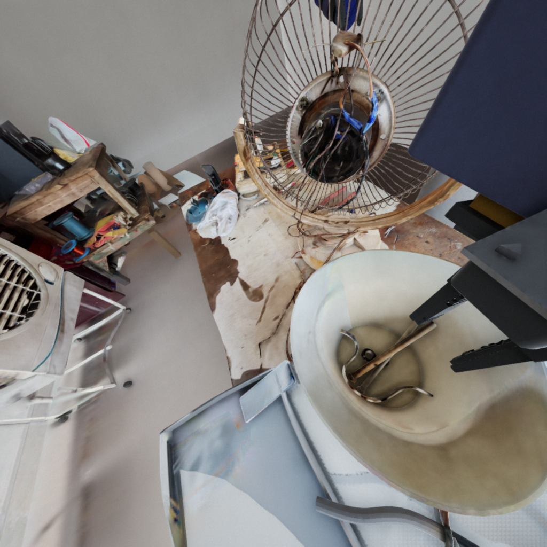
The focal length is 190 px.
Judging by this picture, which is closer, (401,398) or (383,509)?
(383,509)

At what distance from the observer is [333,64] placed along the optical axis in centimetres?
19.9

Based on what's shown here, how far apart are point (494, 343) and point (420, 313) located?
0.031 metres

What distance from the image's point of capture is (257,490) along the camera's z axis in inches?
6.42

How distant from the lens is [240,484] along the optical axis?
168mm

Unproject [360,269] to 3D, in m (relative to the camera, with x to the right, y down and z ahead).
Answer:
(0.081, -0.004, 0.175)

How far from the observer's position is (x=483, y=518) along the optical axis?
0.130m

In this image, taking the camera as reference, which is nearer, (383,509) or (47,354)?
(383,509)

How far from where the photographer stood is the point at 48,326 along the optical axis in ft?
3.100

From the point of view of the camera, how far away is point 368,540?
13.6 cm

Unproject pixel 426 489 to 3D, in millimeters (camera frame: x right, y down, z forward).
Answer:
(76, 107, 93)

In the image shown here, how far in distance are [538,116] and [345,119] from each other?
0.204 meters

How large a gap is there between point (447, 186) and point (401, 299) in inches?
10.67

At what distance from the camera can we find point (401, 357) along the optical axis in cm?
18.5

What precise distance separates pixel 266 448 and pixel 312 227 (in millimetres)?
440

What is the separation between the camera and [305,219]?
18.89 inches

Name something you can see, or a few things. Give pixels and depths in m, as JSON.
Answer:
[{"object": "white cloth rag", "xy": [218, 220], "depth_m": 0.697}, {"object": "white air cooler", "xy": [38, 345], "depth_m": 0.873}, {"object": "silver metal tray", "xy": [250, 426], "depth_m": 0.185}]

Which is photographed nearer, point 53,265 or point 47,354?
point 47,354
